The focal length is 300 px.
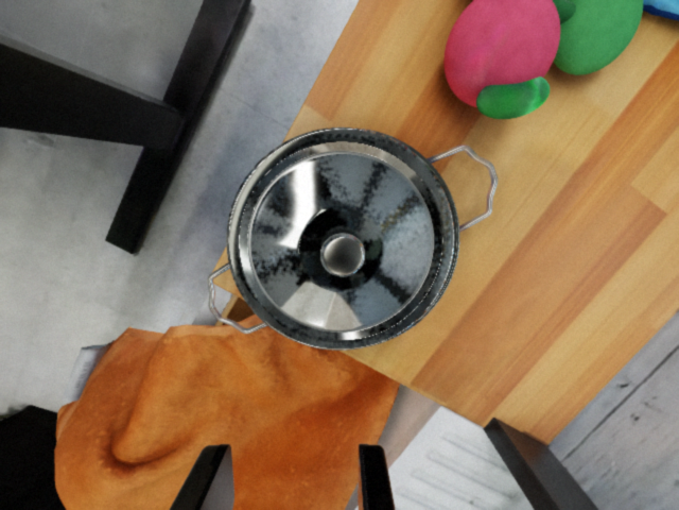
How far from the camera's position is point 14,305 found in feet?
2.52

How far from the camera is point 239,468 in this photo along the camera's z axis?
0.780 ft

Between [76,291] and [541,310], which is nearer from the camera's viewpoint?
[541,310]

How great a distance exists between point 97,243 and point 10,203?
204 mm

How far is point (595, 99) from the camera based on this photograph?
0.15m

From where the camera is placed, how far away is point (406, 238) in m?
0.13

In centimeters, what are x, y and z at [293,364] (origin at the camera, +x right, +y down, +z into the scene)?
(-3.4, 8.0, 21.9)

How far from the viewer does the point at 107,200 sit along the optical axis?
0.71 meters

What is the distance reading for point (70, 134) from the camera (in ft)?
1.31

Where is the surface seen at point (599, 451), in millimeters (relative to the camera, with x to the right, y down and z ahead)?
(155, 117, 179)

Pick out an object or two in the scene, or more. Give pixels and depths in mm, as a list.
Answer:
- black furniture stand (135,116): 495 mm
- steel pan (449,277): 137 mm
- steel lid (358,223): 127 mm

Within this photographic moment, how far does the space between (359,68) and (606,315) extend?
0.20m

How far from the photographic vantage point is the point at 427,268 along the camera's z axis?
13.6 cm

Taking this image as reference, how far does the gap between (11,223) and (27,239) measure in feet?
0.15

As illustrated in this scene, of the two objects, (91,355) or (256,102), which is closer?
(91,355)

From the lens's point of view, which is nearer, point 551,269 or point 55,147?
point 551,269

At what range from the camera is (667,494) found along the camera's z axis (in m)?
0.15

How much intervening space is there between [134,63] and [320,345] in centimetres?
79.3
